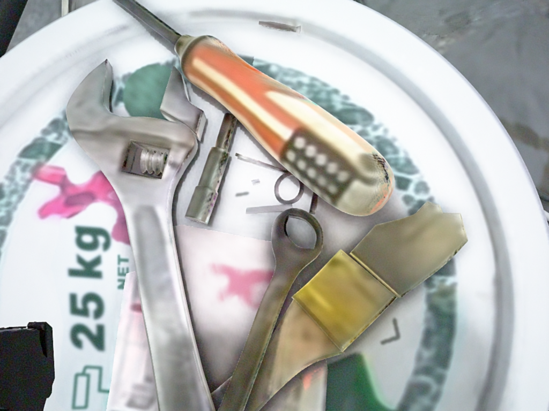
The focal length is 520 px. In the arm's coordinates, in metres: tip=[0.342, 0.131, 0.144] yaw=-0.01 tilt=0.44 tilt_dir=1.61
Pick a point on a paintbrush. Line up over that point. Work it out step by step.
Paintbrush: at (422, 243)
Going straight down, the gripper lands at: (291, 342)
Gap right in the picture ~ 0.060 m
Gap up in the picture ~ 0.043 m
Picture right, in the arm's axes = (cos(yaw), sin(yaw)) = (cos(-0.01), sin(-0.01)) = (1.000, -0.010)
Picture up, in the arm's axes = (-sin(yaw), cos(yaw)) = (0.010, 1.000)
Move = gap right * picture right + gap up * picture up = 0.060 * (1.000, -0.010) + 0.043 * (0.010, 1.000) = (0.060, 0.042) m
Goal = tip + move = (0.342, 0.131) + (0.060, 0.042) = (0.402, 0.173) m
Length of the move = sqrt(0.060**2 + 0.042**2) = 0.073 m
Already lined up (within 0.02 m)? 0.073 >= 0.02, so no
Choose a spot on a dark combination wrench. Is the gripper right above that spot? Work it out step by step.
Dark combination wrench: at (291, 266)
Going straight down, the gripper lands at: (291, 342)
Gap right in the picture ~ 0.001 m
Gap up in the picture ~ 0.033 m
Picture right, in the arm's axes = (cos(yaw), sin(yaw)) = (cos(-0.01), sin(-0.01)) = (1.000, -0.010)
Picture up, in the arm's axes = (-sin(yaw), cos(yaw)) = (0.010, 1.000)
Move = gap right * picture right + gap up * picture up = 0.001 * (1.000, -0.010) + 0.033 * (0.010, 1.000) = (0.001, 0.033) m
Goal = tip + move = (0.342, 0.131) + (0.001, 0.033) = (0.343, 0.164) m
Length of the move = sqrt(0.001**2 + 0.033**2) = 0.033 m
Lined up (within 0.02 m)? 0.033 >= 0.02, so no
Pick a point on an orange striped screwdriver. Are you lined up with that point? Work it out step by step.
Orange striped screwdriver: at (303, 147)
Going straight down, the gripper lands at: (291, 342)
Gap right in the picture ~ 0.006 m
Gap up in the picture ~ 0.081 m
Picture right, in the arm's axes = (cos(yaw), sin(yaw)) = (cos(-0.01), sin(-0.01)) = (1.000, -0.010)
Picture up, in the arm's axes = (-sin(yaw), cos(yaw)) = (0.010, 1.000)
Move = gap right * picture right + gap up * picture up = 0.006 * (1.000, -0.010) + 0.081 * (0.010, 1.000) = (0.007, 0.081) m
Goal = tip + move = (0.342, 0.131) + (0.007, 0.081) = (0.349, 0.212) m
Length of the move = sqrt(0.007**2 + 0.081**2) = 0.081 m
Lined up (within 0.02 m)? 0.081 >= 0.02, so no
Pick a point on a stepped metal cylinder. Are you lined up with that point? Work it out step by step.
Stepped metal cylinder: at (202, 206)
Going straight down, the gripper lands at: (291, 342)
Gap right in the picture ~ -0.041 m
Gap up in the picture ~ 0.062 m
Picture right, in the arm's axes = (cos(yaw), sin(yaw)) = (cos(-0.01), sin(-0.01)) = (1.000, -0.010)
Picture up, in the arm's axes = (-sin(yaw), cos(yaw)) = (0.010, 1.000)
Move = gap right * picture right + gap up * picture up = -0.041 * (1.000, -0.010) + 0.062 * (0.010, 1.000) = (-0.040, 0.062) m
Goal = tip + move = (0.342, 0.131) + (-0.040, 0.062) = (0.302, 0.193) m
Length of the move = sqrt((-0.040)**2 + 0.062**2) = 0.074 m
Lined up (within 0.02 m)? 0.074 >= 0.02, so no
